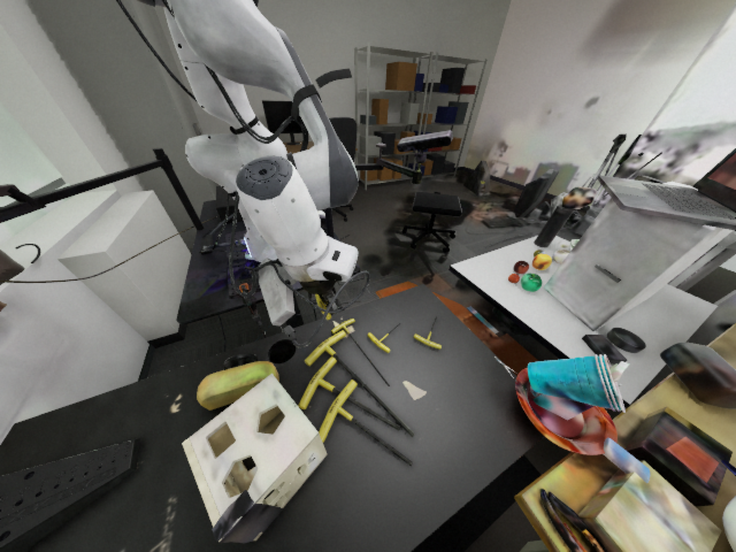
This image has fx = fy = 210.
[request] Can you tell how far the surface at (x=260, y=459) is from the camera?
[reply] Roughly 30.2 centimetres.
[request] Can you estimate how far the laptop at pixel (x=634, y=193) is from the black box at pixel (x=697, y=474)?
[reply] Roughly 69.9 centimetres.
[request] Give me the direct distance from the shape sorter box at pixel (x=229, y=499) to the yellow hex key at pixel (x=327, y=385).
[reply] Roughly 24.6 centimetres.
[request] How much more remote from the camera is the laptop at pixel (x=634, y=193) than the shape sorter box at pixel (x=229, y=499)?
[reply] Roughly 37.9 centimetres.
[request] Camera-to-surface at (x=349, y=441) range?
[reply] Roughly 43.6 centimetres.
